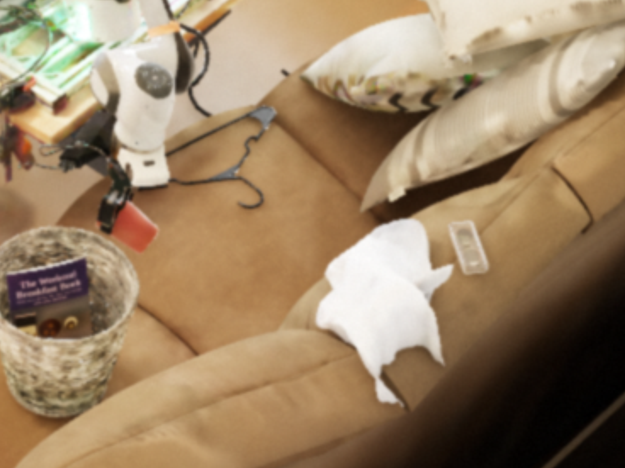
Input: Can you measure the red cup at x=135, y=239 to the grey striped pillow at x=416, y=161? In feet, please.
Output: 2.4 feet.
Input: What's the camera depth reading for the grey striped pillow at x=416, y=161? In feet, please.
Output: 12.7 feet.
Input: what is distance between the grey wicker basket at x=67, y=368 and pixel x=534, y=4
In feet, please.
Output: 3.8 feet.
